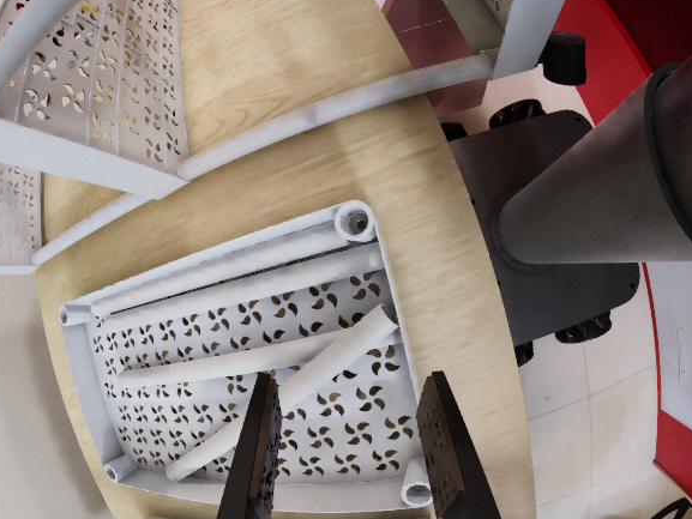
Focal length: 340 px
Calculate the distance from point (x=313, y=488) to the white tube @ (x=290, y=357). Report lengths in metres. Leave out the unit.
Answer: 0.113
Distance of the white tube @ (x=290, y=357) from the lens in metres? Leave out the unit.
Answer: 0.210
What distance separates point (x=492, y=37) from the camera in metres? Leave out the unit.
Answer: 0.200
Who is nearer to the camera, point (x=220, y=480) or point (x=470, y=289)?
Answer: point (x=470, y=289)
